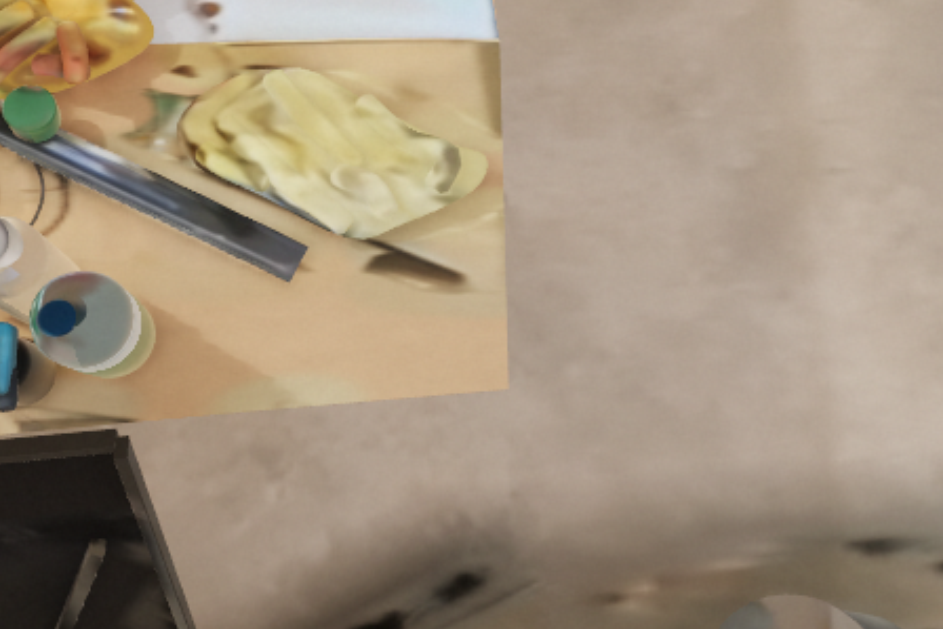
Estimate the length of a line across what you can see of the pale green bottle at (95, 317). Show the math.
Real size ~ 7.4 cm
Edges: (71, 367), (115, 279)
Apparent size = sqrt((115 - 71)**2 + (367 - 279)**2) = 98 px
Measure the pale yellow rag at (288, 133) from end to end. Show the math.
Real size ~ 26.1 cm
Edges: (202, 92), (443, 208)
Apparent size = sqrt((443 - 202)**2 + (208 - 92)**2) = 267 px
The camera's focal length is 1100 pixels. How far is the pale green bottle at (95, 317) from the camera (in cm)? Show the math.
Distance from the camera = focal length * real size / apparent size = 1100 * 7.4 / 98 = 83.1 cm
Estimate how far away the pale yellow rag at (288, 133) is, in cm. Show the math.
Distance from the camera = focal length * real size / apparent size = 1100 * 26.1 / 267 = 107.5 cm
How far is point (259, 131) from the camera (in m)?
1.068
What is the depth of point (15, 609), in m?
1.411
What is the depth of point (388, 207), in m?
1.061
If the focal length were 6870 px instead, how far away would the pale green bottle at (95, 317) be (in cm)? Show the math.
Distance from the camera = focal length * real size / apparent size = 6870 * 7.4 / 98 = 518.8 cm
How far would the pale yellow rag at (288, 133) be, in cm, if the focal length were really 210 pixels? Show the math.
Distance from the camera = focal length * real size / apparent size = 210 * 26.1 / 267 = 20.5 cm
